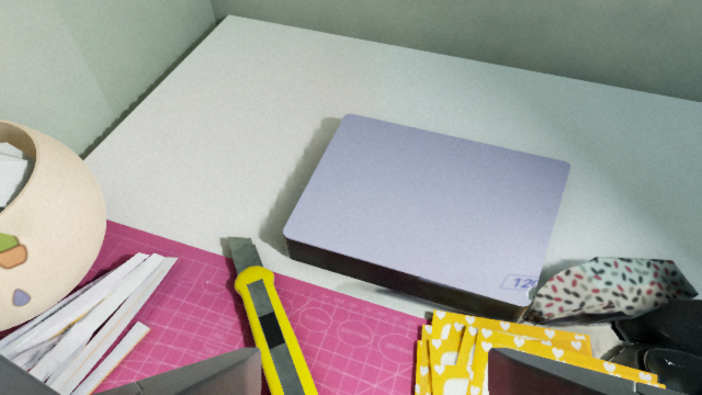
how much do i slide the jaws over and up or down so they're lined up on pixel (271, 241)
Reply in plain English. Jog 0.07 m to the left and 0.00 m up.
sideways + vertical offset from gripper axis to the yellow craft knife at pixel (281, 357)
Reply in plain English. The alignment correction needed for the yellow craft knife at pixel (281, 357) in gripper coordinates is 0.05 m to the left and 0.06 m down.
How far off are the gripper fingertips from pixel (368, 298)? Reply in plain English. Pixel (368, 298) is 0.21 m away.
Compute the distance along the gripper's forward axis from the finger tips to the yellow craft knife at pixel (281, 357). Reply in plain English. I'd say 0.16 m.
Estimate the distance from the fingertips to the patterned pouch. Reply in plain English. About 0.23 m from the patterned pouch.
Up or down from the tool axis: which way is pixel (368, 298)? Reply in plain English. For pointing at pixel (368, 298), the required vertical shift in the end effector's frame is down.
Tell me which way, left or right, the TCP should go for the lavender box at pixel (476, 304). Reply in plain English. Right, judging by the image.
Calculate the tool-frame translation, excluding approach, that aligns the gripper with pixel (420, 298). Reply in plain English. To center pixel (420, 298) on the tool axis, the gripper moves 0.04 m to the right and 0.03 m down.
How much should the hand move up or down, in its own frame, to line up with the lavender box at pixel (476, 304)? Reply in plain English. The gripper's vertical error to the lavender box at pixel (476, 304), expressed in its own frame, is 0.03 m down.
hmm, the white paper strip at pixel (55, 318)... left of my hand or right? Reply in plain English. Should be left.
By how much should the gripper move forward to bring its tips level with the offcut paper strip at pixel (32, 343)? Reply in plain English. 0.17 m in the pointing direction.
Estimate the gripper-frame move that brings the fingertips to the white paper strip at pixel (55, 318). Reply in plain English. Using the gripper's own axes, the move from the fingertips to the white paper strip at pixel (55, 318) is 0.19 m to the left, 0.04 m down and 0.18 m forward.
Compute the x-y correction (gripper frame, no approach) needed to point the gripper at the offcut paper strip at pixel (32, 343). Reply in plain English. In the gripper's own frame, pointing the fingers straight at the offcut paper strip at pixel (32, 343) calls for a shift of 0.20 m to the left and 0.05 m down.
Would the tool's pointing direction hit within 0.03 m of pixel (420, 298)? No.
